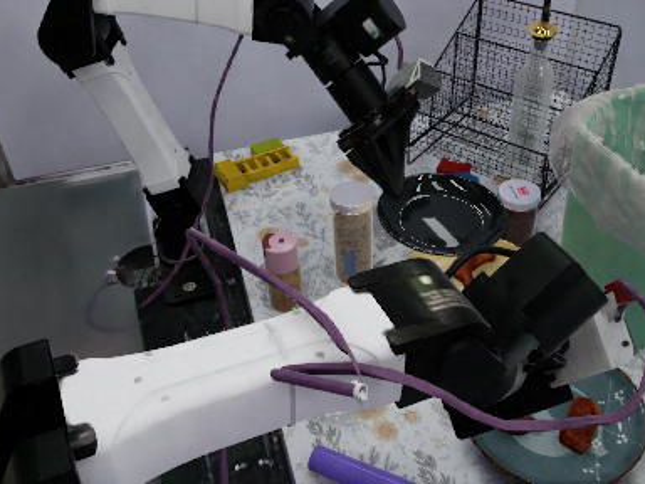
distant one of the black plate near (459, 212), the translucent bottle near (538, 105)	The translucent bottle.
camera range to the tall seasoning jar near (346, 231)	984 millimetres.
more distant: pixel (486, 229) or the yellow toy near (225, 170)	The yellow toy near (225, 170).
